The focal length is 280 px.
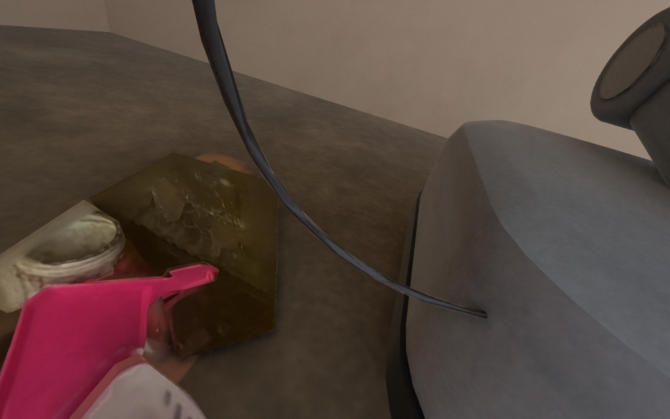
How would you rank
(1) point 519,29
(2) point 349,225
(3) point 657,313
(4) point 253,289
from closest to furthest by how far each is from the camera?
1. (3) point 657,313
2. (4) point 253,289
3. (2) point 349,225
4. (1) point 519,29

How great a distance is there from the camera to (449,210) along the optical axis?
28.5cm

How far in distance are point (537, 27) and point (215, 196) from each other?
4.806 ft

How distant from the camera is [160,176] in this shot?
0.476m

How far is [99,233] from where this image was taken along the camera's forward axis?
0.316 metres

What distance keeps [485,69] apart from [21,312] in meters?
1.607

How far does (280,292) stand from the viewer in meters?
0.426

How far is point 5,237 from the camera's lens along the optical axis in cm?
39.6

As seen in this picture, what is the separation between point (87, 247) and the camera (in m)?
0.298

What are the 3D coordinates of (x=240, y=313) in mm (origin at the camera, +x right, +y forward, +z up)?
(-122, 364, -134)

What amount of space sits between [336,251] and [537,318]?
111 mm

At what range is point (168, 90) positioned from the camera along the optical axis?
1.083m

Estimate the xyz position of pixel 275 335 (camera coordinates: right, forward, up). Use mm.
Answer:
(-77, 367, -164)

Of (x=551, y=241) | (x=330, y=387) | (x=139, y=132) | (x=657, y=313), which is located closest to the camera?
(x=657, y=313)

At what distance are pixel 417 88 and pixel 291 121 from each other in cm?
70.8

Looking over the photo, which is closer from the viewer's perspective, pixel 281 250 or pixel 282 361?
pixel 282 361

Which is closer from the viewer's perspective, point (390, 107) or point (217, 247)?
point (217, 247)

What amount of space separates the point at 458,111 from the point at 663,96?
115.0cm

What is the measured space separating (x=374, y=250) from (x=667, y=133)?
16.45 inches

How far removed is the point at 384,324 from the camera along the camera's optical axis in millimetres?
421

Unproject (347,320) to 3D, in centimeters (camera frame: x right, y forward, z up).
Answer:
(1.9, 41.2, -16.2)

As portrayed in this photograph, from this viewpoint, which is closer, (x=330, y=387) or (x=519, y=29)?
(x=330, y=387)

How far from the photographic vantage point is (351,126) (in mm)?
1249
